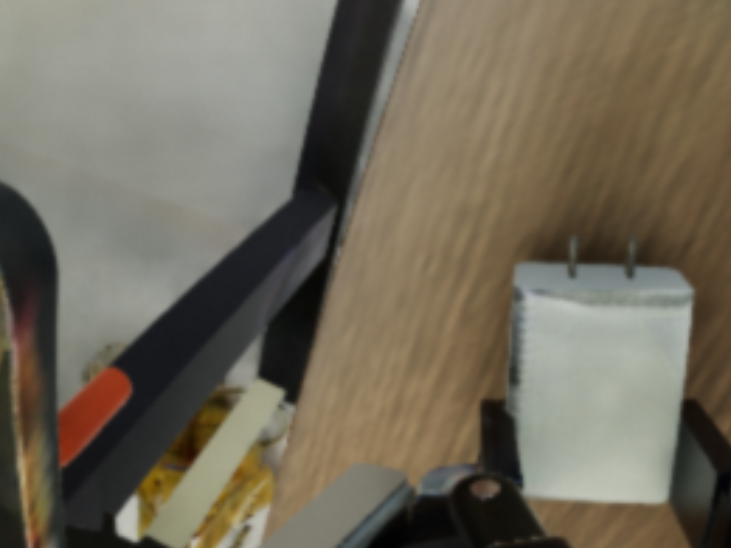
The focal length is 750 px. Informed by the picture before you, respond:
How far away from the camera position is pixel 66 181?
1060 mm

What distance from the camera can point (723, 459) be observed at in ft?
0.412

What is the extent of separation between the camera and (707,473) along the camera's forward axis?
0.126 meters

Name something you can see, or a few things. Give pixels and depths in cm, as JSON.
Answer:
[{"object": "white charger", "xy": [597, 442], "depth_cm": 14.7}]

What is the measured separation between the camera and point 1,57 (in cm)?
100.7

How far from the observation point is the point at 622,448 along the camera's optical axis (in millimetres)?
146

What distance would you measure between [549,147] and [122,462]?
424 mm

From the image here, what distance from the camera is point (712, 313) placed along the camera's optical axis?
0.162 metres

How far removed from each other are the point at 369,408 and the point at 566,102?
0.314 feet

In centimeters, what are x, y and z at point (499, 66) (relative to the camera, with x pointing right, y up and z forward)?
(2.8, 4.5, 15.4)

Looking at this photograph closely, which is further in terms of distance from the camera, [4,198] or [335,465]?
[335,465]

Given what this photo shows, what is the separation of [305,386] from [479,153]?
0.263ft

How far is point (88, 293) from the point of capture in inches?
44.61

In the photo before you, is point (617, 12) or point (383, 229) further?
point (383, 229)

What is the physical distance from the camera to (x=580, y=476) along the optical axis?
14.9 cm

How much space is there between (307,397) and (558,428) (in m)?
0.078

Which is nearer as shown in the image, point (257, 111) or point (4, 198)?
point (4, 198)

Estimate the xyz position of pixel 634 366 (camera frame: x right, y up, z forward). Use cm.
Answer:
(5.3, -1.8, 14.2)
